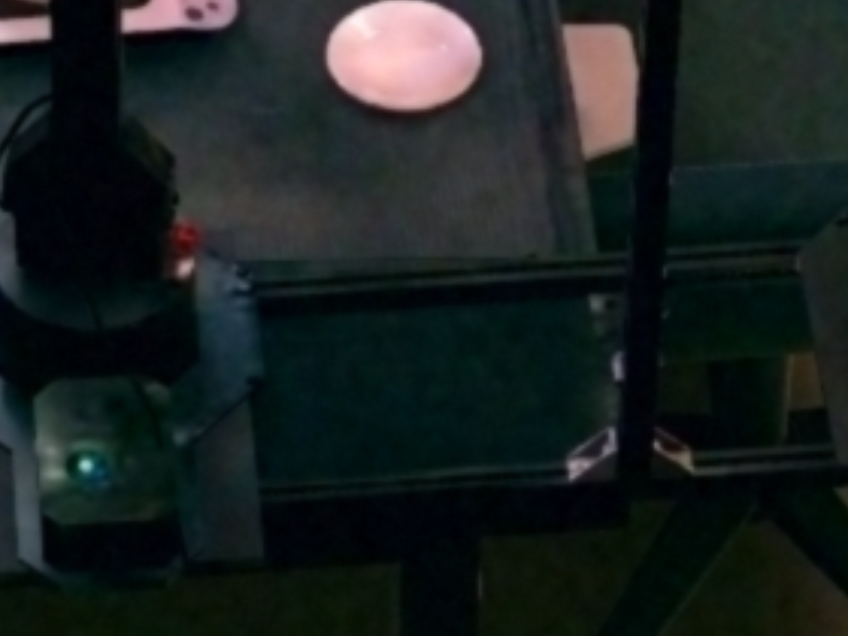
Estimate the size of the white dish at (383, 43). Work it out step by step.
Physical size ~ 9.9 cm
Edge pixels: (327, 56), (481, 56)
Size in the image = 481 - 327 = 154 px
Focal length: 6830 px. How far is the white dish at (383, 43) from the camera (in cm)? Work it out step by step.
Distance from the camera = focal length * physical size / size in the image = 6830 * 9.9 / 154 = 439.1 cm
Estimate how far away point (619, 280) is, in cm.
425.7
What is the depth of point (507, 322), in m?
4.25
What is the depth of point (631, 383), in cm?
407.0
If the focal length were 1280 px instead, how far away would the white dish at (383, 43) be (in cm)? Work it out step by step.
Distance from the camera = focal length * physical size / size in the image = 1280 * 9.9 / 154 = 82.3 cm
